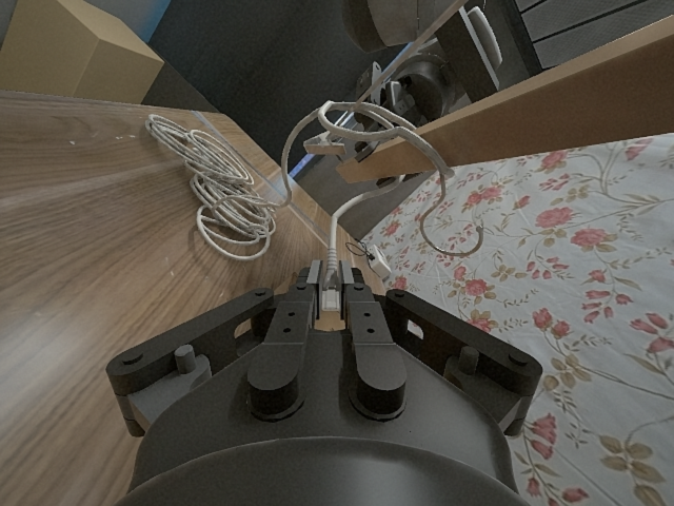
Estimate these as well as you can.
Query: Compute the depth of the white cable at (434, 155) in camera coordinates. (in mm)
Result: It's 129 mm away.
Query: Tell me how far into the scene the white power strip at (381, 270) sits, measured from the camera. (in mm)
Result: The camera is 849 mm from the white power strip at (381, 270).
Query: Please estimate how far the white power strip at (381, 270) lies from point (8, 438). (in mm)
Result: Estimated: 801 mm.
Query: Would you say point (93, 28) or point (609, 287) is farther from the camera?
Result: Point (93, 28), I'd say.
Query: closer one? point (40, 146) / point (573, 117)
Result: point (573, 117)
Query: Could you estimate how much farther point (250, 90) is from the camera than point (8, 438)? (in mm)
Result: Around 1545 mm deeper.
